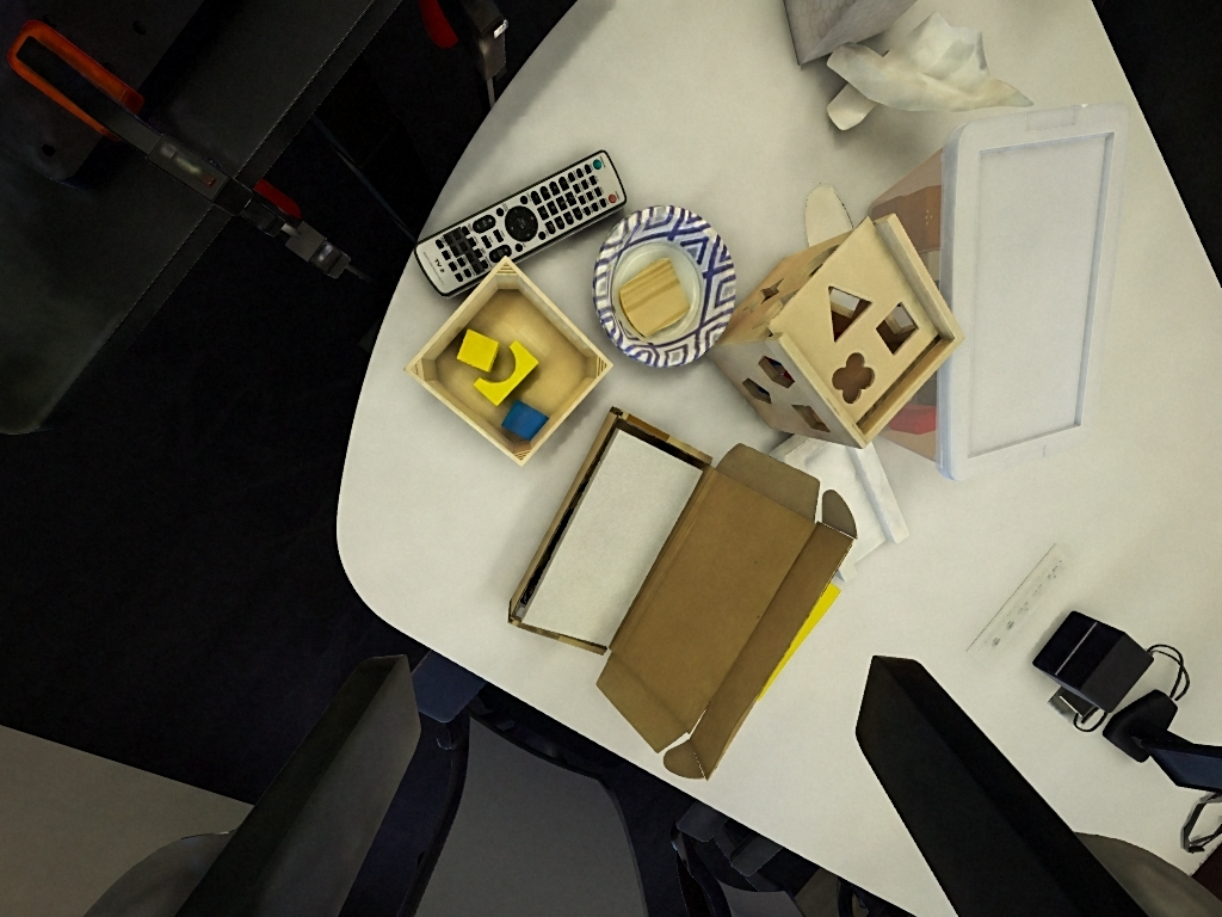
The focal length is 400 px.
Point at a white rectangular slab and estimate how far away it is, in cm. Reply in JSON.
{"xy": [594, 533], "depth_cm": 42.2}
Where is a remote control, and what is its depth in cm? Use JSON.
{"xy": [575, 210], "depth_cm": 37.9}
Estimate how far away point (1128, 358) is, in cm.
61.5
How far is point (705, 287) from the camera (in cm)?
43.2
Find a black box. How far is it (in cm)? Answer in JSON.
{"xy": [1104, 659], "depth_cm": 65.9}
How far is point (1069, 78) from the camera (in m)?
0.490
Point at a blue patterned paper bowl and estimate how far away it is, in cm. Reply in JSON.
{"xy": [682, 229], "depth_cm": 40.0}
